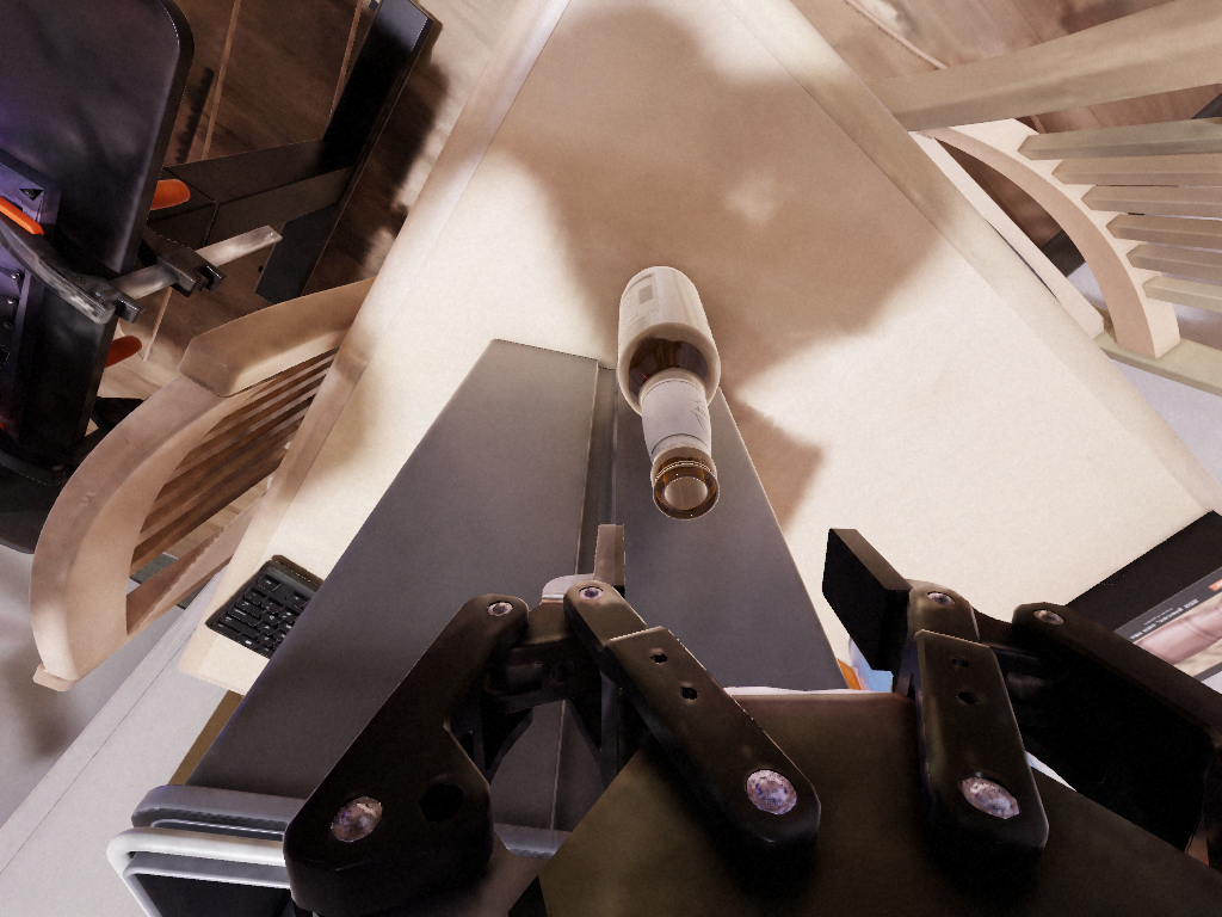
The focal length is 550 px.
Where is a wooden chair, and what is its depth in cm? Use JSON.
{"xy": [135, 481], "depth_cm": 41.3}
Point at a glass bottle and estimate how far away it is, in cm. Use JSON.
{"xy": [649, 371], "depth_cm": 28.2}
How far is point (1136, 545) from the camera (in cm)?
53.0
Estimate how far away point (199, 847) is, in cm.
12.6
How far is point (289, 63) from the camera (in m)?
0.973
